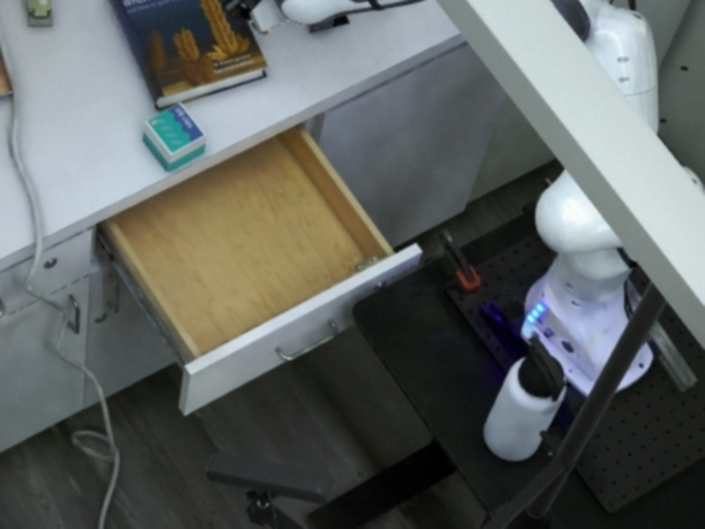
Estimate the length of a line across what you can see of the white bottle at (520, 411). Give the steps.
Real span ≈ 8.8 cm
Opposite edges: (496, 398), (548, 426)
Apparent span = √((548 − 496)² + (426 − 398)²) = 59 px
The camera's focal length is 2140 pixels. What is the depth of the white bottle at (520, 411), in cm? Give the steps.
Depth = focal length × real span / apparent span = 2140 × 8.8 / 59 = 319.2 cm
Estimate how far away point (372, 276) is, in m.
3.438
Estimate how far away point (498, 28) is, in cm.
191.0
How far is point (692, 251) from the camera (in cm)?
181.7
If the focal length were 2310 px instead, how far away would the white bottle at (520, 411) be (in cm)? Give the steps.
Depth = focal length × real span / apparent span = 2310 × 8.8 / 59 = 344.5 cm
